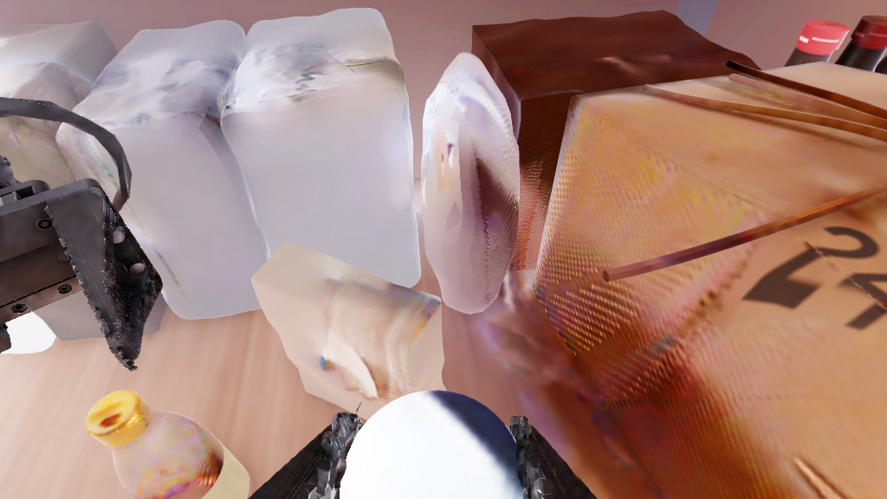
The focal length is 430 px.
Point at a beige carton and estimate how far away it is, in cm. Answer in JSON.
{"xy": [348, 313], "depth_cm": 33.1}
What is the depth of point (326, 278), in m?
0.358
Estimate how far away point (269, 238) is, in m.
0.499
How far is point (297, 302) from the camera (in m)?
0.344
